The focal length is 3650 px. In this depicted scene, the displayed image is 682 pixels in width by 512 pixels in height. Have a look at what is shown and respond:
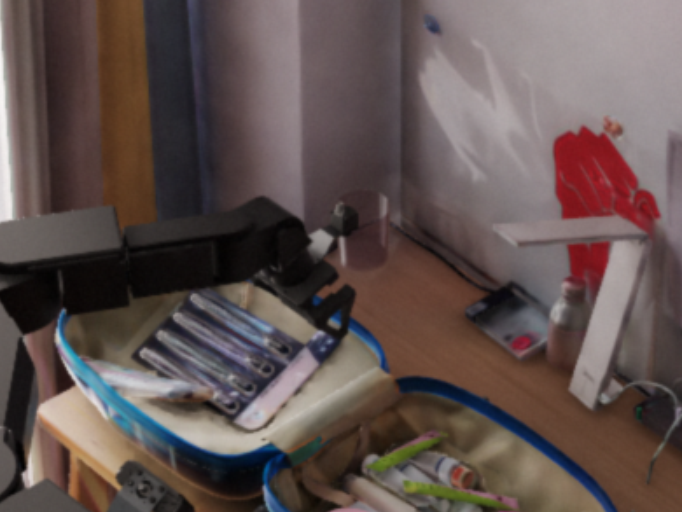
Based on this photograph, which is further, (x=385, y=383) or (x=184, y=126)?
(x=184, y=126)

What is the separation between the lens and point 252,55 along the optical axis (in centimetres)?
470.5

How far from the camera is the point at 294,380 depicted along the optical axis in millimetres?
4546

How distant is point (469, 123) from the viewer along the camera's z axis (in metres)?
4.70

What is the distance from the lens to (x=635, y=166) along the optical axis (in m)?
4.45

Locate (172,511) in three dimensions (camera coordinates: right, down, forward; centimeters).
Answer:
(-17.9, 27.1, 388.3)

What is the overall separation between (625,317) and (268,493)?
20.63 inches

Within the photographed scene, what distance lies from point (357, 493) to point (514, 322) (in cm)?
43.2

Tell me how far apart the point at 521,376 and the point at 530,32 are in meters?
0.45

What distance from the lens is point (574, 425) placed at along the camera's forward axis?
455.9 cm

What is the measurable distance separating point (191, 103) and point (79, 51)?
0.20 m

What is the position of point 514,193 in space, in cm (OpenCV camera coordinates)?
(22.3, -8.1, 468.3)

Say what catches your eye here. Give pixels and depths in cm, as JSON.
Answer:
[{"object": "white desk lamp", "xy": [602, 322], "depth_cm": 453.3}]

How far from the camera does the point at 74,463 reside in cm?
461.4

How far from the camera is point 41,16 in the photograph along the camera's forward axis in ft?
14.86

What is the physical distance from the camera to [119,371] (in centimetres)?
458.9

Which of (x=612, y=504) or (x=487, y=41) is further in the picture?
(x=487, y=41)
